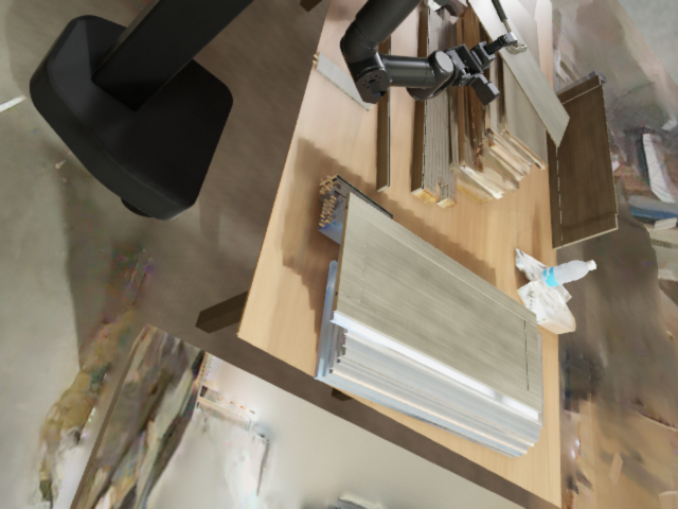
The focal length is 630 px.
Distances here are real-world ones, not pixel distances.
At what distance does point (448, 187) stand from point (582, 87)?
3.693 feet

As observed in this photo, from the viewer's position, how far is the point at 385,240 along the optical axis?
1.452 metres

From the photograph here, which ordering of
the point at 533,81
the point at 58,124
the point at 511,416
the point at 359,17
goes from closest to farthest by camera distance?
the point at 359,17 < the point at 511,416 < the point at 58,124 < the point at 533,81

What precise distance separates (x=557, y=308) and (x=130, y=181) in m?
1.459

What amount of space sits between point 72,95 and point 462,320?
4.246ft

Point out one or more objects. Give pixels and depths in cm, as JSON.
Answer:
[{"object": "long grey strip", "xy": [416, 158], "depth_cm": 187.9}, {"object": "crumpled white wrapper", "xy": [530, 270], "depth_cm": 213.5}, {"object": "flat panel", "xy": [535, 88], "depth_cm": 207.2}, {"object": "clear water bottle", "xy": [557, 277], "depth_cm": 212.3}]

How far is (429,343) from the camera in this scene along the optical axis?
4.747 feet

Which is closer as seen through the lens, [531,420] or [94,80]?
[531,420]

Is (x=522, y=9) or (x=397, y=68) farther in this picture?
(x=522, y=9)

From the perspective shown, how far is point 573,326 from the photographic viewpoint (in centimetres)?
217.3

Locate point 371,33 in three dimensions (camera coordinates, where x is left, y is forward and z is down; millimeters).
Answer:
(-69, 1345, -471)

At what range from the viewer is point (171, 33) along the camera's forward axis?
1.710 metres

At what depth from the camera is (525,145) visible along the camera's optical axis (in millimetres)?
1894

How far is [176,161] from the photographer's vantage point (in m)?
2.048

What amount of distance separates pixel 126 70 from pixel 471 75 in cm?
99.6

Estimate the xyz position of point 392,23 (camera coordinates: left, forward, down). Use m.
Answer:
(-0.113, 1.326, -0.485)

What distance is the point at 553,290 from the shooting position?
7.212ft

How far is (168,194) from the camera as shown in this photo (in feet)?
6.531
